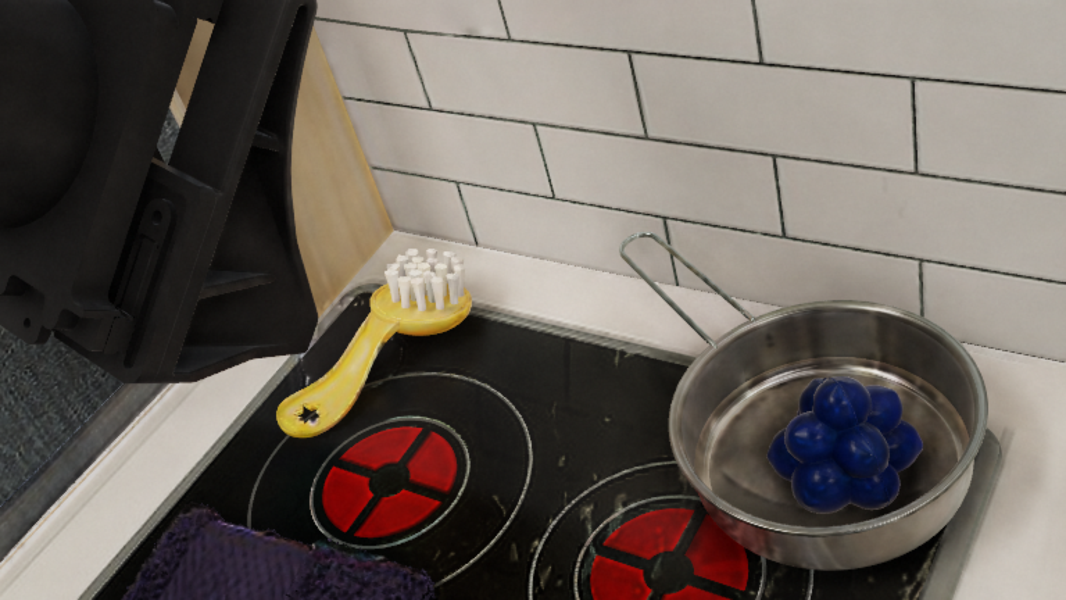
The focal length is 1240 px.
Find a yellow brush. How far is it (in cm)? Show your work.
Location: (435, 304)
Endpoints: (276, 413), (463, 261)
Apparent span = √((463 − 276)² + (413 − 261)²) = 241 px
True span ≈ 9.6 cm
Depth = focal length × true span / apparent span = 1240 × 9.6 / 241 = 49.4 cm
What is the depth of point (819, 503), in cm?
38.9
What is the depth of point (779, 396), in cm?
43.9
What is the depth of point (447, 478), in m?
0.449
